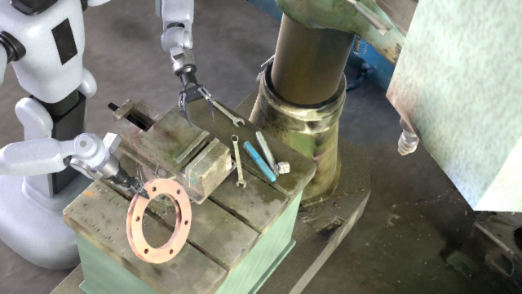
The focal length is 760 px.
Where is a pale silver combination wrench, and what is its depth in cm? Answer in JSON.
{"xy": [238, 162], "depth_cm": 269.5}
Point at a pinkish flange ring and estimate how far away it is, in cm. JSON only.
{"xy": [135, 216], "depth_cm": 230.2}
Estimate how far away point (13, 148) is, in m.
2.069
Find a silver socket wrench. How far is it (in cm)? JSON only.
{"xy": [272, 167], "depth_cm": 268.0}
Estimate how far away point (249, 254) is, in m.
2.691
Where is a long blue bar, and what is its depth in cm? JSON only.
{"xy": [272, 179], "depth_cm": 265.0}
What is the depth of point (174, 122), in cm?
258.8
